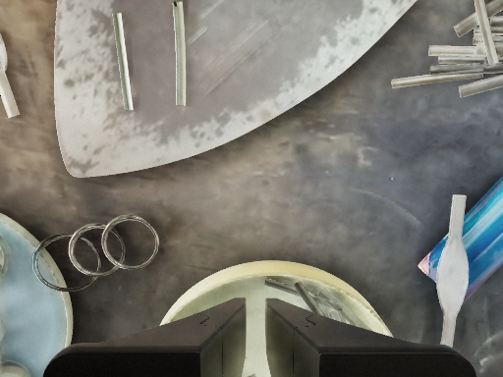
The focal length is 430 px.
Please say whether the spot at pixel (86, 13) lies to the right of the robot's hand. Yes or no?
no

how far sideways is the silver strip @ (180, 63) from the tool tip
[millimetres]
26 mm to the left

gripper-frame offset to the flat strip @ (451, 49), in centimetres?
7.2 cm to the right; 8.9 cm up; 2.8 cm forward

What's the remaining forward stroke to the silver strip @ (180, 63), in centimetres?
1.9 cm

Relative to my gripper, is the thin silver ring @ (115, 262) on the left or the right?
left

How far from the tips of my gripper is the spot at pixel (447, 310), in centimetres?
7.7 cm

